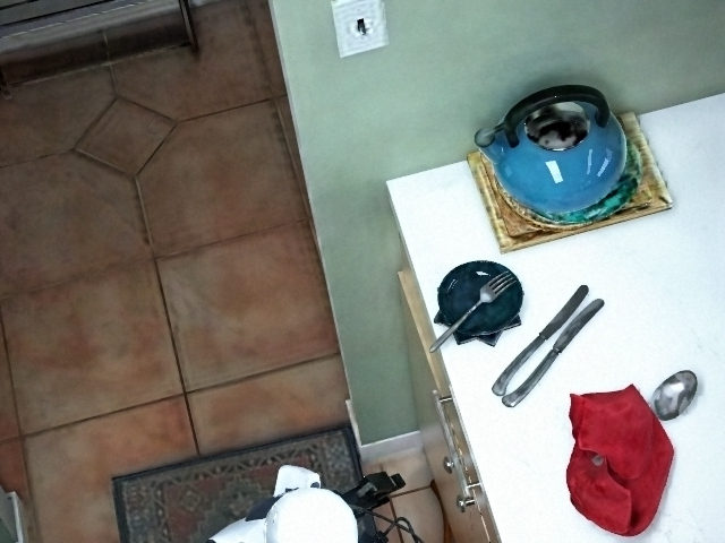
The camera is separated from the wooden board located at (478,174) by 291 centimetres.
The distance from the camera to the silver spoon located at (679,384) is 268 centimetres.
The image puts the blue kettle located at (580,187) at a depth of 274 centimetres.
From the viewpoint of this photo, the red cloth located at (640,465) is 262 centimetres away.
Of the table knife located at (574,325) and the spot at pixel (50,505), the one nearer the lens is the table knife located at (574,325).
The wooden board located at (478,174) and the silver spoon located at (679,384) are 48 centimetres apart.
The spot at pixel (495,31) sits 270 centimetres from the camera.
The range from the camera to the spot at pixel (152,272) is 399 centimetres.
